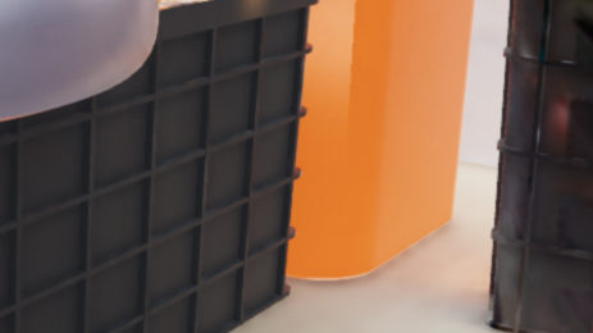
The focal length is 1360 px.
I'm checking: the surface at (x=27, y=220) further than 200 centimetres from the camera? No.
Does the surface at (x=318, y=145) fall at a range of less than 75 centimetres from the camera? No.
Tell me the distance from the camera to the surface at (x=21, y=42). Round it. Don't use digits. Sixty-nine centimetres.
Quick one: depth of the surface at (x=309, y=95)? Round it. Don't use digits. One hundred fourteen centimetres.
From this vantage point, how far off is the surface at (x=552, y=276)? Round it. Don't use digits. One hundred six centimetres.
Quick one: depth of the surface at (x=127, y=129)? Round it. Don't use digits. Eighty-eight centimetres.
